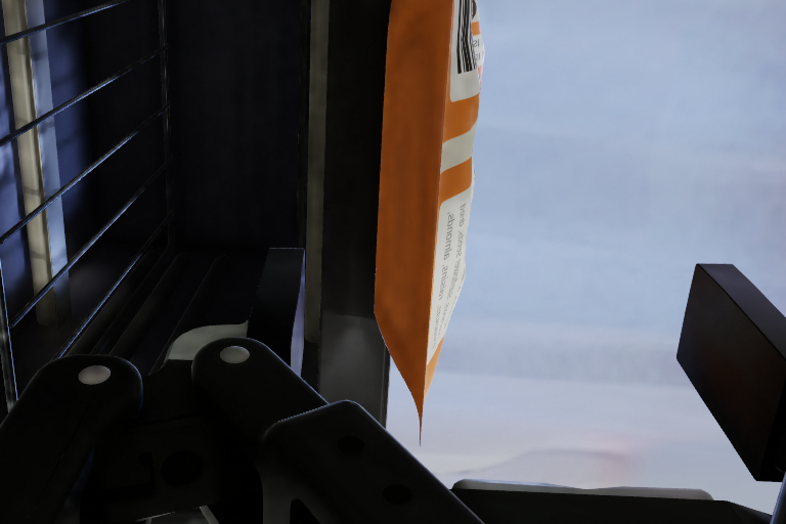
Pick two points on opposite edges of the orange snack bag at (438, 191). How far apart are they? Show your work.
Actual size ≈ 2.3 cm
Endpoints: (379, 188), (472, 194)
Apparent size = √((472 - 379)² + (194 - 188)²) = 93 px
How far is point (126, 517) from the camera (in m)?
0.113
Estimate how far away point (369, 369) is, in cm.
25.9
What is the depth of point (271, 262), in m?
0.152
